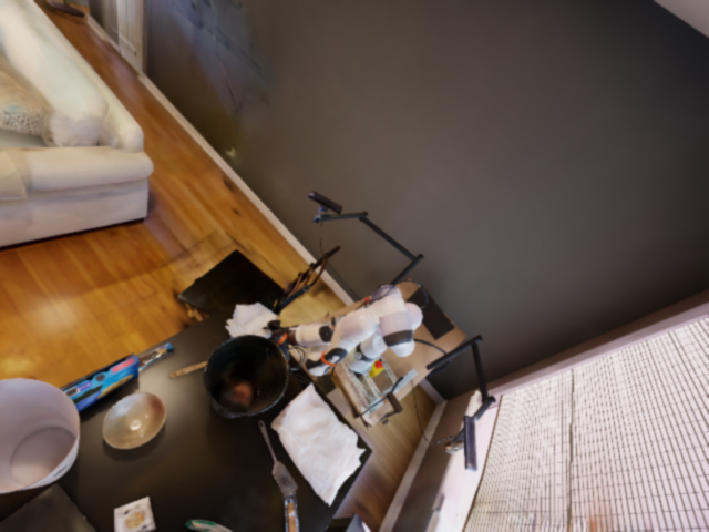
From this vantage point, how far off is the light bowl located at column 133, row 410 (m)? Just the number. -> 0.98
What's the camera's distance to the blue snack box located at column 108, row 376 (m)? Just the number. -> 0.89
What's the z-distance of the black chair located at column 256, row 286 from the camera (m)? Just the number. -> 1.89
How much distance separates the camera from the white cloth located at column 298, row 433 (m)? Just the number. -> 1.18
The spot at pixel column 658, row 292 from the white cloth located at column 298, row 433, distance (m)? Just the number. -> 1.91
